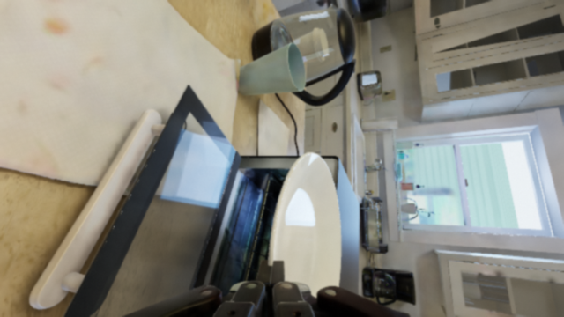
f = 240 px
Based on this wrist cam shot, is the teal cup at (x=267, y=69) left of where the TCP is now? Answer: Yes.
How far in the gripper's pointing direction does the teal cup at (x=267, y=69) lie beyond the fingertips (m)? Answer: 0.265 m.
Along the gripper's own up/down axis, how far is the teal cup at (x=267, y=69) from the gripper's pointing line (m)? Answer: Up 0.263 m.
